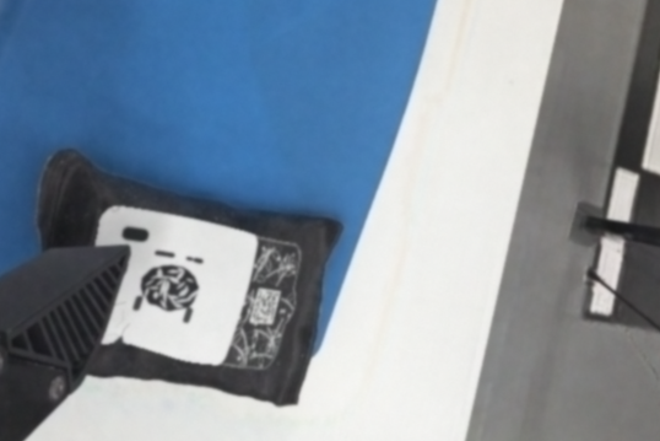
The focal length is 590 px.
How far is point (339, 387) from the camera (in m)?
0.40
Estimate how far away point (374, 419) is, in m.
0.41
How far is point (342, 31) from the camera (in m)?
0.29
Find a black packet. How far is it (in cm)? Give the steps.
Location: (184, 273)
Endpoints: (147, 380), (193, 196)
Apparent size = sqrt((193 - 147)^2 + (380 - 196)^2) = 190 px
True size: about 7.4 cm
Depth = focal length * true size / apparent size = 590 * 7.4 / 190 = 23.0 cm
